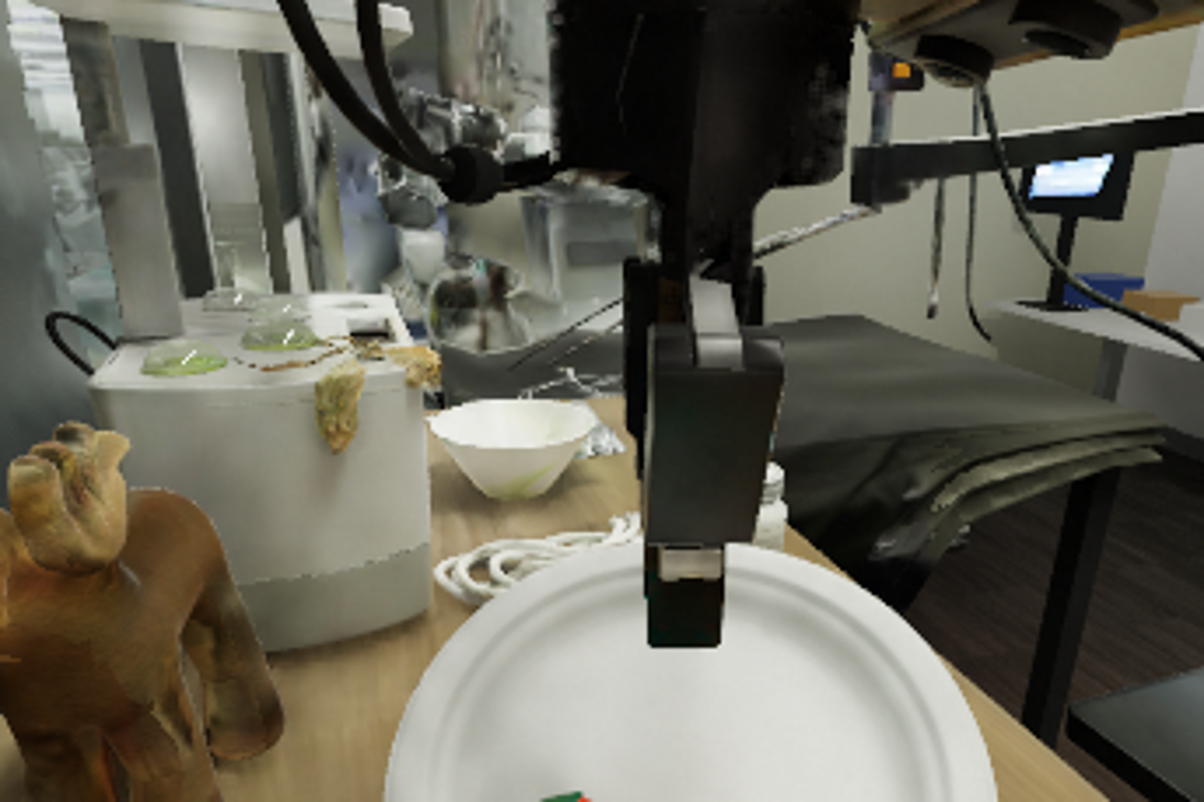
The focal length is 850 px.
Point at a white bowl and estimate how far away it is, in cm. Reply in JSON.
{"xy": [488, 453], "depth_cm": 59.7}
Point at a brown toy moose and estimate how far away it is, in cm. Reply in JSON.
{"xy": [103, 628], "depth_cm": 26.6}
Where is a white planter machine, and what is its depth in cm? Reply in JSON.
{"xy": [330, 579], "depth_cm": 43.3}
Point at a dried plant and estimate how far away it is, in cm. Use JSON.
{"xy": [337, 411], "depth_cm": 39.9}
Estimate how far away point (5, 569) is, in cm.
22.6
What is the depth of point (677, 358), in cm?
16.7
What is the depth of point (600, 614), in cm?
38.4
